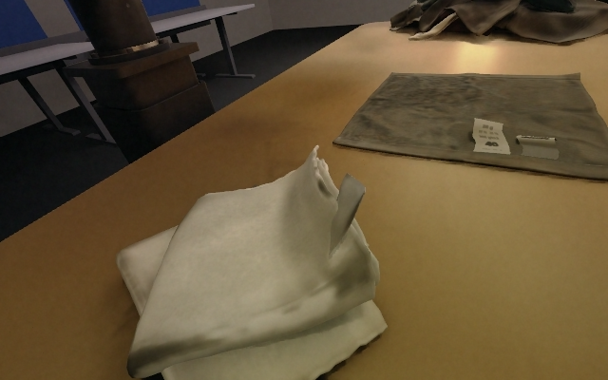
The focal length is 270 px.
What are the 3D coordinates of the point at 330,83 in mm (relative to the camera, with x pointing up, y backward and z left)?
(229, -575, -56)

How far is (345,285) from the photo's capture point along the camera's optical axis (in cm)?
14.3

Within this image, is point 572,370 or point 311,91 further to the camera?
point 311,91

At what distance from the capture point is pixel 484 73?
504 millimetres

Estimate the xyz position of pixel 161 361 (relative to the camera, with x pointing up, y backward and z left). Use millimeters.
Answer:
(-91, -142, 76)

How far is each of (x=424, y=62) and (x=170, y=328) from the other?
676mm

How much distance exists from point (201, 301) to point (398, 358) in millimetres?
123

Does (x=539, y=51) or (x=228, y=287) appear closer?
(x=228, y=287)

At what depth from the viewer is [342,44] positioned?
85.2 centimetres

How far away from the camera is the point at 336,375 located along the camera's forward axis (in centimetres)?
16.0

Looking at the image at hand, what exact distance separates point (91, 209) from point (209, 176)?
0.468 ft

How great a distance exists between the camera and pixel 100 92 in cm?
47.7

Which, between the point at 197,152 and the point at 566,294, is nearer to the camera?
the point at 566,294

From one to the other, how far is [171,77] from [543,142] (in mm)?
556

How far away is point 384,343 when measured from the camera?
6.70 inches

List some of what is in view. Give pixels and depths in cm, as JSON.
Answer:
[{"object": "folded white towel", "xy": [240, 246], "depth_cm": 18.9}, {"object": "heaped grey towel", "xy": [481, 10], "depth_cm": 67.1}]

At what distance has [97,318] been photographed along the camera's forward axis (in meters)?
0.210

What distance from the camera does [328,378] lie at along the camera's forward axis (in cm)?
16.0
